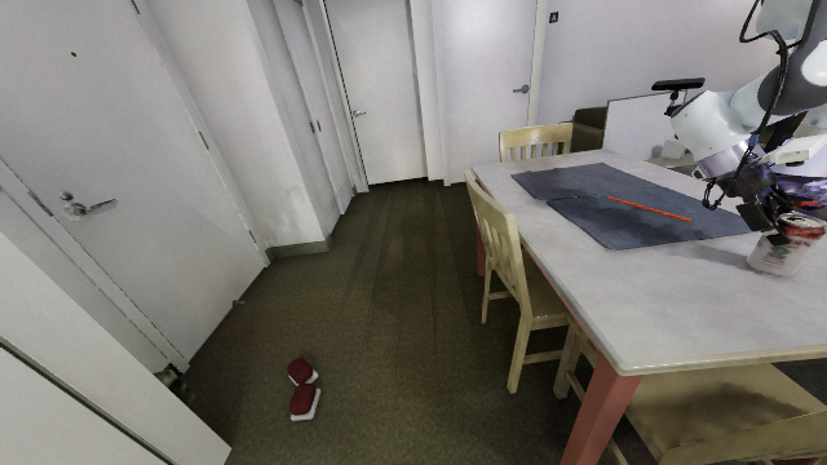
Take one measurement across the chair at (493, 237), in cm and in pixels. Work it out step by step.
True size ≈ 81.5 cm
Opposite edges: (467, 170), (543, 361)
Size in pixels = sqrt((543 - 467)^2 + (361 - 170)^2) = 206 px
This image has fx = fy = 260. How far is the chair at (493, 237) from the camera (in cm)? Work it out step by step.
Distance = focal length * true size / size in pixels = 260 * 81.5 / 206 = 102.9 cm
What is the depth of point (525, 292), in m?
0.836
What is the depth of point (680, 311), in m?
0.511
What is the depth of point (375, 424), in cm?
108.6
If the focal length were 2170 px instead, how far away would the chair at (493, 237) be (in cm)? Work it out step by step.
Distance = focal length * true size / size in pixels = 2170 * 81.5 / 206 = 858.5 cm
